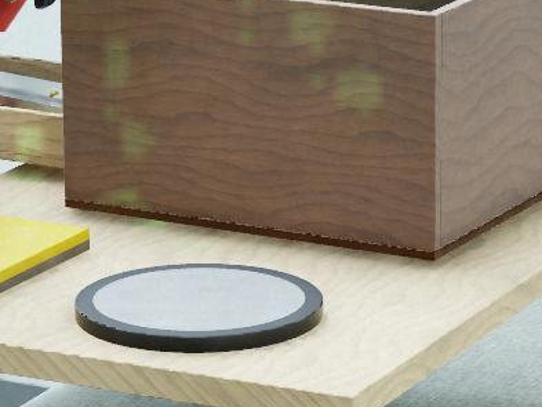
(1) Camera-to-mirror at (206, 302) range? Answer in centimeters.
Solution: roughly 102.7 cm
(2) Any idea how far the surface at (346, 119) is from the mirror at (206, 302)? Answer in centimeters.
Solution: roughly 8.7 cm
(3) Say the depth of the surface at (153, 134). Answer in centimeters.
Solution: roughly 111.6 cm
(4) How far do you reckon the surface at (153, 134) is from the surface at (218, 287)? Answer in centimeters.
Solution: roughly 9.0 cm
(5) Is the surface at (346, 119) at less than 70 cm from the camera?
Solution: no
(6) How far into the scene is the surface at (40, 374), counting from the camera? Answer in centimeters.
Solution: roughly 100.4 cm
